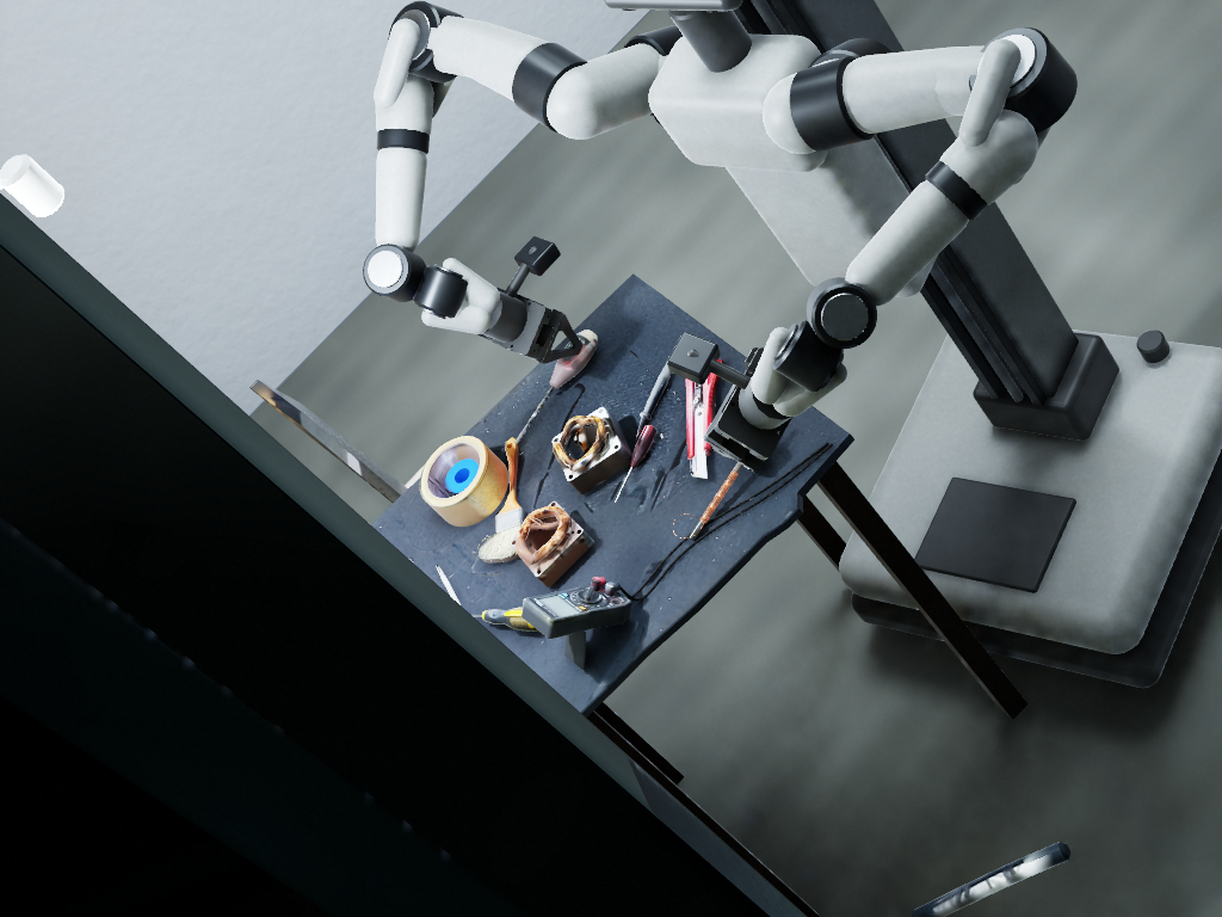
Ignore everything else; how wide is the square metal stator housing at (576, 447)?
Approx. 0.09 metres.

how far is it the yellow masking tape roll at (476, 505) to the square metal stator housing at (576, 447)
Approx. 0.15 metres.

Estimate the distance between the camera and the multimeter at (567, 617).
Approx. 2.45 metres.

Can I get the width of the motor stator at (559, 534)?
Approx. 0.08 metres.

